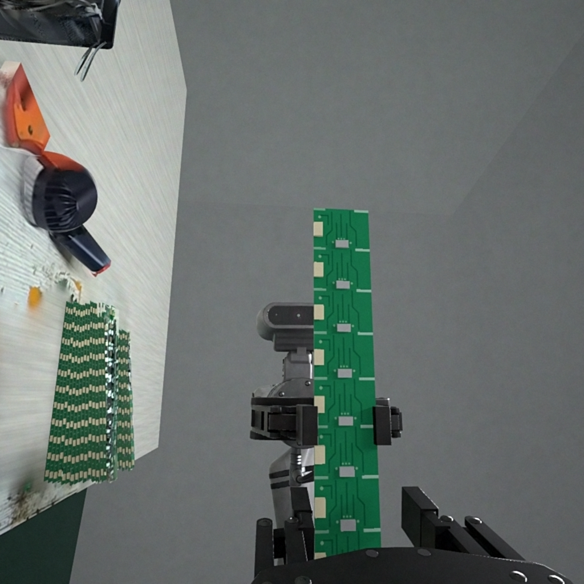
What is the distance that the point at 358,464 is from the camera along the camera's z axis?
0.643ft

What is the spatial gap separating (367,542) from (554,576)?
0.090 metres

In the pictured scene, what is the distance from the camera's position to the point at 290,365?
39.8cm

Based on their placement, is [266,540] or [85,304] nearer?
[266,540]

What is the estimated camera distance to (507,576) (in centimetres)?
11.6

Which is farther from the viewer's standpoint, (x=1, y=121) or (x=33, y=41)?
(x=1, y=121)

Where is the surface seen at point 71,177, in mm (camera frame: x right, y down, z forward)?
(-264, -137, 497)

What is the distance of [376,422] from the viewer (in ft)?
0.646

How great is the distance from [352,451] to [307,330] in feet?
0.649

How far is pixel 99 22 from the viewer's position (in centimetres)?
38.4

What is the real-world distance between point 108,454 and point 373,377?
49.7cm

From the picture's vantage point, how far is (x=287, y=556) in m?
0.130

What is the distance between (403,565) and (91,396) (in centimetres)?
57.1

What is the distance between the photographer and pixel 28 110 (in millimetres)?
458

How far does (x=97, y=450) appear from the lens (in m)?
0.571

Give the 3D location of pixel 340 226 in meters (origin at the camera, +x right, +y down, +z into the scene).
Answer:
(0.026, -0.036, 0.225)
